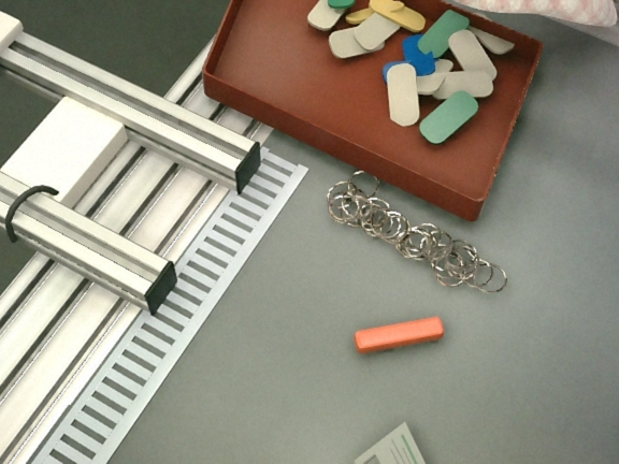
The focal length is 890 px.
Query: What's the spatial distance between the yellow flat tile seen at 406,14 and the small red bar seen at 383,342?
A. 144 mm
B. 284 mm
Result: B
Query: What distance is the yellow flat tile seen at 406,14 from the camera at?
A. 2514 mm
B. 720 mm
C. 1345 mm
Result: B
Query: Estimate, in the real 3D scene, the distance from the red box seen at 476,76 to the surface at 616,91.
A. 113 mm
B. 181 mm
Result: A
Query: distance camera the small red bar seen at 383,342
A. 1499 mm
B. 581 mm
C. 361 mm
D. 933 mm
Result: B
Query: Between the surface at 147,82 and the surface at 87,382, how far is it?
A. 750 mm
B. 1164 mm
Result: B
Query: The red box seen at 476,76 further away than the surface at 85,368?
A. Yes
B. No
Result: A
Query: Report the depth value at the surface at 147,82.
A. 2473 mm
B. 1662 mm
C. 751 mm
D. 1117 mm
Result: B
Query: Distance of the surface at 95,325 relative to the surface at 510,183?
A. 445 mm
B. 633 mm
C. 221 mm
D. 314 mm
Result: D
